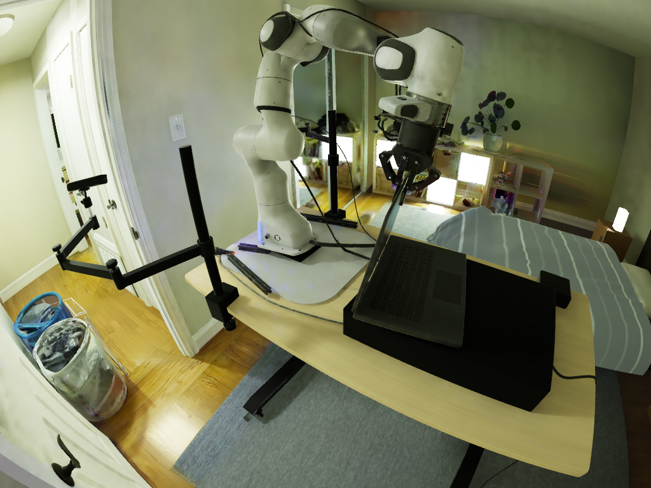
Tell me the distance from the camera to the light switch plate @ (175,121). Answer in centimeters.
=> 120.9 centimetres
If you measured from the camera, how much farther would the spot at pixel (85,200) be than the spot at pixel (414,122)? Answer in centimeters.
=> 23.0 centimetres
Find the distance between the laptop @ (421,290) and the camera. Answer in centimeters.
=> 64.2 centimetres
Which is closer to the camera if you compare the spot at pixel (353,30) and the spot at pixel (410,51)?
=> The spot at pixel (410,51)
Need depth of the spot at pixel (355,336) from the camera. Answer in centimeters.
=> 66.1 centimetres
